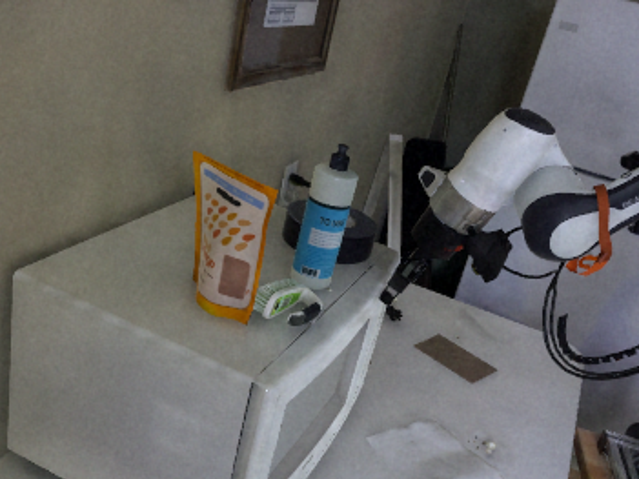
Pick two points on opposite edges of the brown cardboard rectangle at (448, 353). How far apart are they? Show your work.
Real span: about 15.6 cm
Opposite edges: (426, 340), (484, 376)
Apparent span = sqrt((484 - 426)^2 + (376 - 340)^2) = 68 px
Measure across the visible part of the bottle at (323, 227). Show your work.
Real span: about 6.1 cm
Opposite edges: (302, 222), (343, 232)
Apparent span = sqrt((343 - 302)^2 + (232 - 222)^2) = 42 px
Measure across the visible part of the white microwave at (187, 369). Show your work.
Real span: about 53.1 cm
Opposite edges: (11, 317), (345, 417)
Apparent span = sqrt((345 - 11)^2 + (417 - 317)^2) = 349 px
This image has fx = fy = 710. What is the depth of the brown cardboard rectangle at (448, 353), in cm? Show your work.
Depth = focal length * real span / apparent span = 710 * 15.6 / 68 = 162.9 cm
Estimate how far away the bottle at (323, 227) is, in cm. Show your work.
Depth = focal length * real span / apparent span = 710 * 6.1 / 42 = 103.1 cm
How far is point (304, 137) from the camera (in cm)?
176.3
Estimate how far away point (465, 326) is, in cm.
173.9
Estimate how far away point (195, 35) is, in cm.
114.0
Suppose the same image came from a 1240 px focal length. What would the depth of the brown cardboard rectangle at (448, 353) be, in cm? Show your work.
Depth = focal length * real span / apparent span = 1240 * 15.6 / 68 = 284.5 cm
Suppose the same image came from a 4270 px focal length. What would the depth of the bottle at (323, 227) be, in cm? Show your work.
Depth = focal length * real span / apparent span = 4270 * 6.1 / 42 = 620.2 cm
